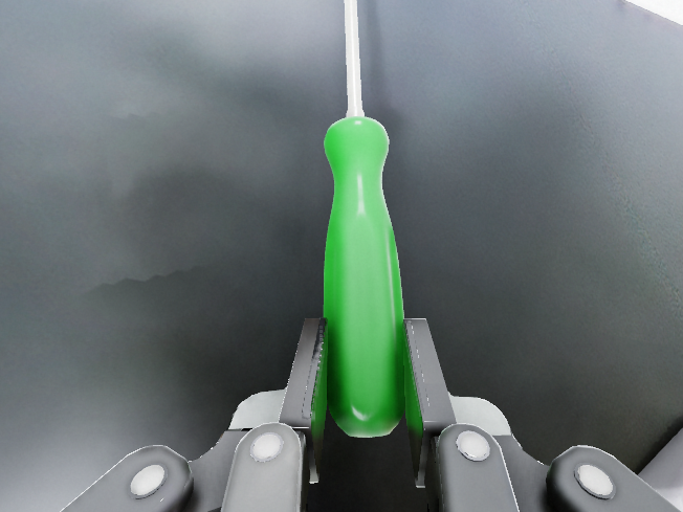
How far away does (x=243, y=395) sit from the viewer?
16.1 cm

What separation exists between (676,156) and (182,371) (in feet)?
1.161

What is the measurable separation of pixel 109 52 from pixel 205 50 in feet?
0.150

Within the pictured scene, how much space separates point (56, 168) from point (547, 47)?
30.6cm

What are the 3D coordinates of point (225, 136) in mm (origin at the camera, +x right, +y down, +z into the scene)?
(-60, -62, 182)

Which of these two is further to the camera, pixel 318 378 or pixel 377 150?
pixel 377 150

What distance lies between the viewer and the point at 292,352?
0.168 m

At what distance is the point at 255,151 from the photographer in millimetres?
184

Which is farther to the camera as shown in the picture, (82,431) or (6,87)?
(6,87)

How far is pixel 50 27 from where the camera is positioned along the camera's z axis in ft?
0.580

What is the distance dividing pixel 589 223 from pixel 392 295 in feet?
0.620

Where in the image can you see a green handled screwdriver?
(374, 363)

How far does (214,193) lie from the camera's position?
0.176m

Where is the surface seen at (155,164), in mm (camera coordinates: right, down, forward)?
(-91, -45, 173)

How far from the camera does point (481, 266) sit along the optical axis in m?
0.195

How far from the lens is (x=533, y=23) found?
237mm

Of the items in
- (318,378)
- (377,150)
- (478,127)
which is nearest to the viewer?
(318,378)

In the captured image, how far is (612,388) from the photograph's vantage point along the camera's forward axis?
0.196 metres
